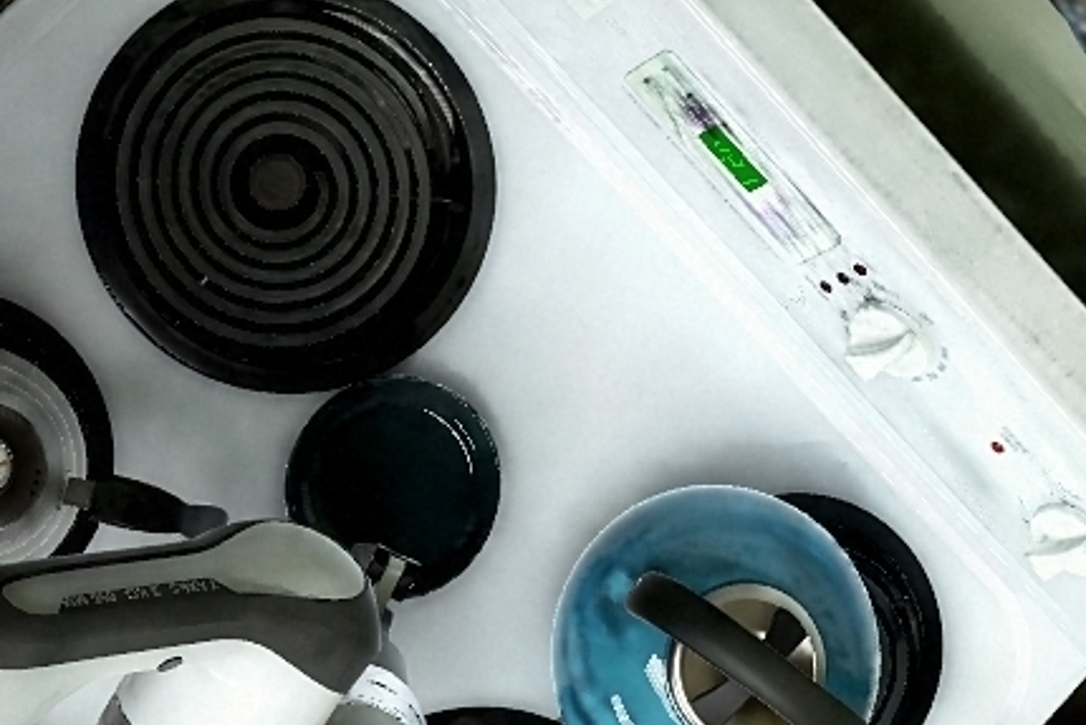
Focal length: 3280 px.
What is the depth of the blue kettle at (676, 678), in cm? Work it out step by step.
True span ≈ 19.3 cm
Opposite edges: (560, 711), (876, 622)
Span in pixels = √((876 - 560)² + (711 - 622)²) = 328 px
Depth = focal length · true span / span in pixels = 3280 · 19.3 / 328 = 193.0 cm
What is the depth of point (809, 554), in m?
1.917
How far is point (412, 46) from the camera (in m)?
1.938
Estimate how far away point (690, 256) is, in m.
2.000
